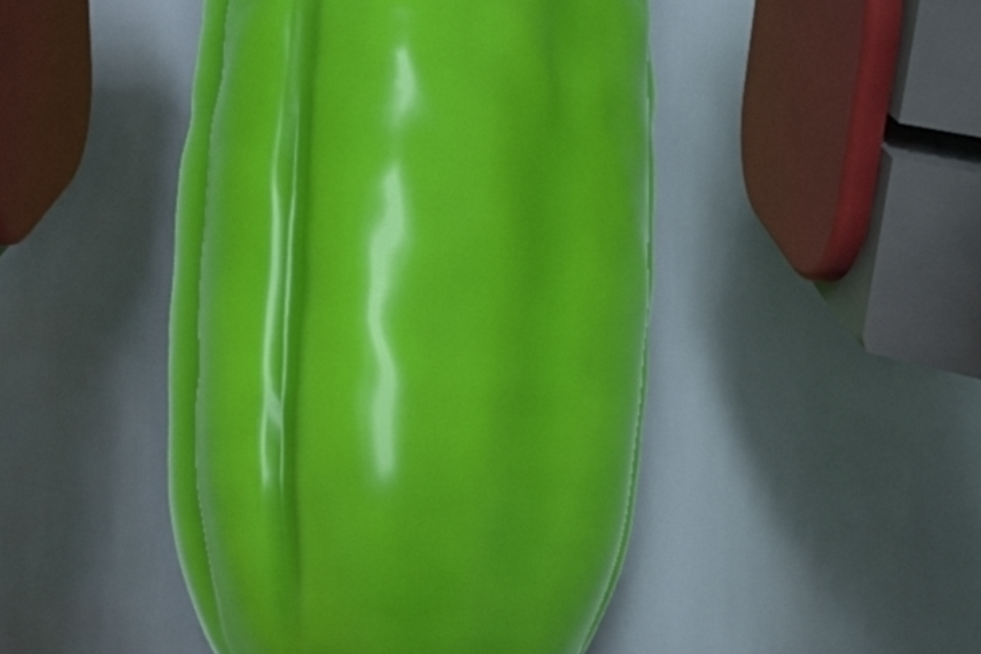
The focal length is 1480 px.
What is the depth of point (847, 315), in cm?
11.6
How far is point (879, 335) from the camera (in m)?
0.112
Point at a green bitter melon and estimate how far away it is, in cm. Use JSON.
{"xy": [326, 396], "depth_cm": 12.8}
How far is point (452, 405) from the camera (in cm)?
12.8
